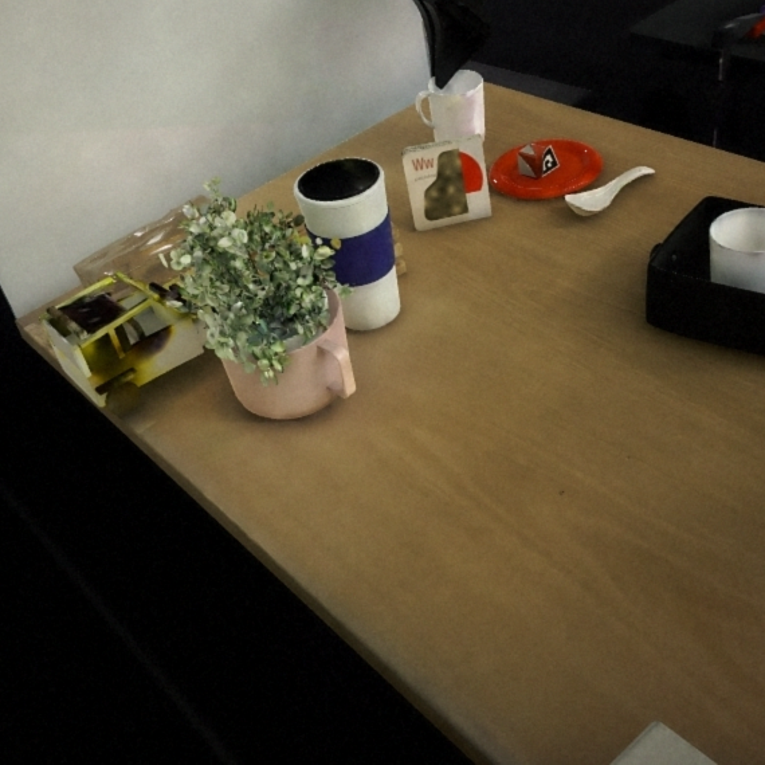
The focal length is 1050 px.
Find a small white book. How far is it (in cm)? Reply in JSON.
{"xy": [447, 195], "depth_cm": 119.8}
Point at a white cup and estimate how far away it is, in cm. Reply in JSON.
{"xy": [451, 102], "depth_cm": 128.0}
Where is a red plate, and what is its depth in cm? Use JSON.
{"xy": [573, 175], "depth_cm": 124.9}
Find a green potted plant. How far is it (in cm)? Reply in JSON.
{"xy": [282, 308], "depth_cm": 96.9}
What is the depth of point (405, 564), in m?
0.838
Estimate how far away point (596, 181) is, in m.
1.232
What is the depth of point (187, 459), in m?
0.990
